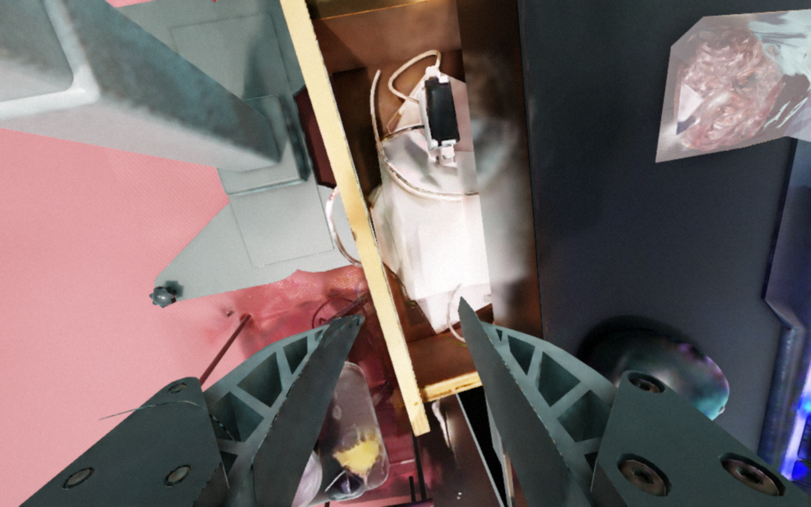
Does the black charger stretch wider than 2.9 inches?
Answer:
no
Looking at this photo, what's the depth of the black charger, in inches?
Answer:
around 10.1 inches
